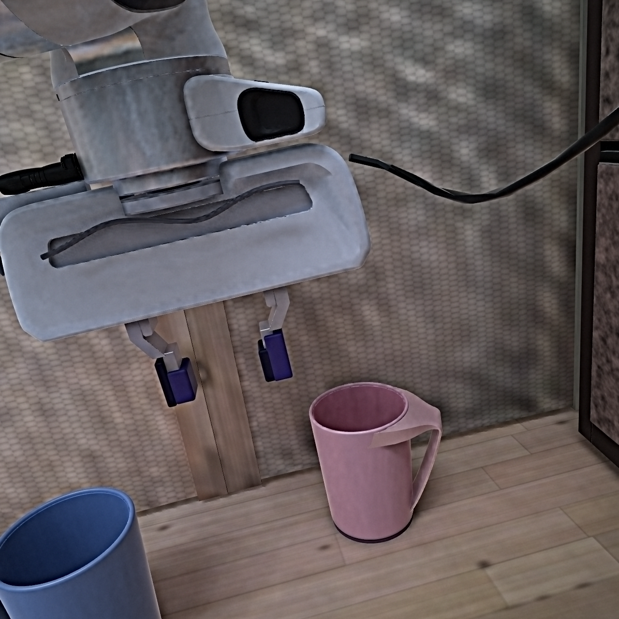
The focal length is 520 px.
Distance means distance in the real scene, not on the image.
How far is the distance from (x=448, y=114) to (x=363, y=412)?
247 millimetres

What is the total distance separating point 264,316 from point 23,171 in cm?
20.6

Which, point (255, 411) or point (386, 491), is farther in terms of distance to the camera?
point (255, 411)

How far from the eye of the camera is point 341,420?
0.427m

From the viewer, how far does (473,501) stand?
1.365 feet

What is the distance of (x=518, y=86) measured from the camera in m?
0.407

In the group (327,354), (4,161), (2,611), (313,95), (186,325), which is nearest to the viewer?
(313,95)

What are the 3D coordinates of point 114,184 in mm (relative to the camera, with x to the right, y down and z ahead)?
(-101, -65, 269)

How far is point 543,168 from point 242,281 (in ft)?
0.554

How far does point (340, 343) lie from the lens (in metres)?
0.446

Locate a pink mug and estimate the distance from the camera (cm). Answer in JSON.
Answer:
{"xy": [385, 498], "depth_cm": 37.6}

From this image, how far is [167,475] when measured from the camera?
45.0cm

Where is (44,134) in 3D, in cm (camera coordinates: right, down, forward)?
(-18.2, -12.0, 35.6)

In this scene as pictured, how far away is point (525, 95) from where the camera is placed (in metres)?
0.410

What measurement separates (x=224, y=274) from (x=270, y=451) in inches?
9.06

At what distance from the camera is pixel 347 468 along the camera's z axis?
0.368 metres

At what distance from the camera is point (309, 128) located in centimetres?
25.6

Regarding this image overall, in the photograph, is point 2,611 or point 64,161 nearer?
point 64,161
